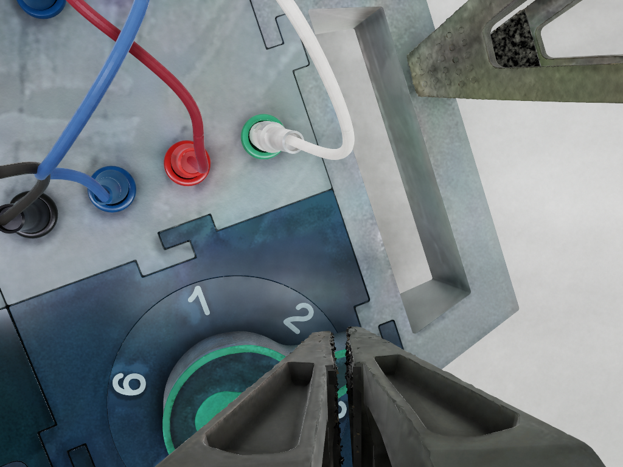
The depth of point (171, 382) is 7.7 in.
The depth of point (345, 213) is 8.4 in.
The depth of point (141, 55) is 5.0 in.
